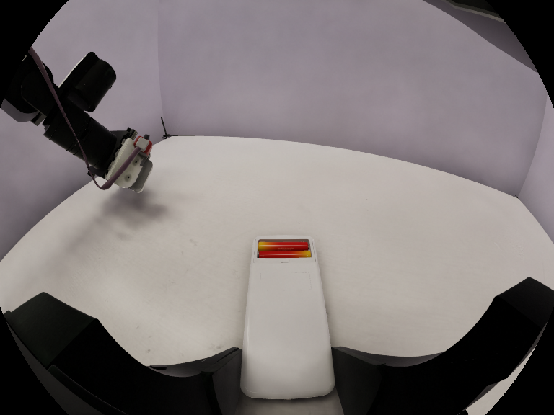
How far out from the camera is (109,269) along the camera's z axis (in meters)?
0.16

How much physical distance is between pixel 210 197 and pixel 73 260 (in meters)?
0.21

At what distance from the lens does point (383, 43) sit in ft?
0.95

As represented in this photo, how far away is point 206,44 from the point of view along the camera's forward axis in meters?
0.40

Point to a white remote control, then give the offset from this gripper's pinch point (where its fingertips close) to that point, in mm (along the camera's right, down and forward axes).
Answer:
[293,337], offset (4, -7, 3)

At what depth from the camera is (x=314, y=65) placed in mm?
373

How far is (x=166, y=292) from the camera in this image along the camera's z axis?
0.14m

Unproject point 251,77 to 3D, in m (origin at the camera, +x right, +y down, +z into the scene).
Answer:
(-0.064, -0.324, 0.431)

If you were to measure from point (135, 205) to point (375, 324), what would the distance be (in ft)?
1.07

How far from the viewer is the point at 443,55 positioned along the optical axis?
244 millimetres

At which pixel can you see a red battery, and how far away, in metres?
[286,244], 0.171 metres

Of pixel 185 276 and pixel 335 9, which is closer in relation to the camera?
pixel 185 276

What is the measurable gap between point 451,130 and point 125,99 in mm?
866

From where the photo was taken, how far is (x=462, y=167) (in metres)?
0.36

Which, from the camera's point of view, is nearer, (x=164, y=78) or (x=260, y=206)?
(x=260, y=206)

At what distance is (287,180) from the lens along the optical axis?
0.994 ft

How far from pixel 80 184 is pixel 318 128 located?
635mm

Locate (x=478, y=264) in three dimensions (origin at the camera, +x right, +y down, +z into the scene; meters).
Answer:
(0.242, 0.068, 0.150)

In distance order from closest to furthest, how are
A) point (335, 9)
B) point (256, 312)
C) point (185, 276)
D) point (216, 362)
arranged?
point (216, 362)
point (256, 312)
point (185, 276)
point (335, 9)
